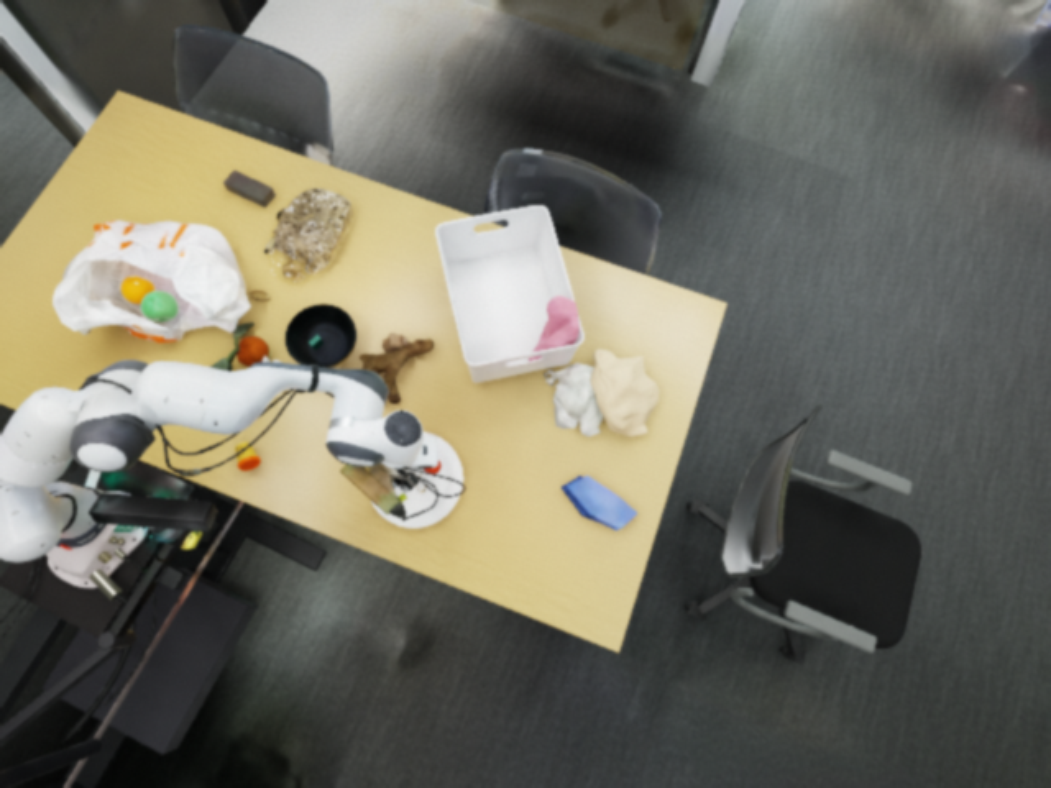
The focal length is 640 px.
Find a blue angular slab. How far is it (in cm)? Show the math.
Pixel: (595, 501)
Endpoints: (566, 483), (627, 523)
Apparent size = sqrt((627 - 566)^2 + (523 - 483)^2) = 73 px
Real size: about 16.7 cm
Distance = focal length * real size / apparent size = 640 * 16.7 / 73 = 146.4 cm
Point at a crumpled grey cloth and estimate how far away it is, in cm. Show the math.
Pixel: (570, 404)
Endpoints: (568, 367), (583, 434)
Apparent size = sqrt((583 - 568)^2 + (434 - 367)^2) = 69 px
Real size: about 17.0 cm
Distance = focal length * real size / apparent size = 640 * 17.0 / 69 = 157.7 cm
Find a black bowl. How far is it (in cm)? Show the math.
Pixel: (321, 324)
Endpoints: (285, 335), (356, 335)
Apparent size = 356 - 285 = 71 px
Real size: about 16.8 cm
Distance = focal length * real size / apparent size = 640 * 16.8 / 71 = 151.4 cm
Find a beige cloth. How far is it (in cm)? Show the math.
Pixel: (624, 396)
Endpoints: (618, 433), (628, 357)
Apparent size = sqrt((628 - 618)^2 + (433 - 357)^2) = 77 px
Real size: about 19.0 cm
Distance = focal length * real size / apparent size = 640 * 19.0 / 77 = 157.9 cm
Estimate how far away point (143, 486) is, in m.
1.545
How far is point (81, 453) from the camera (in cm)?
101.1
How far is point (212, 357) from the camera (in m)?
1.583
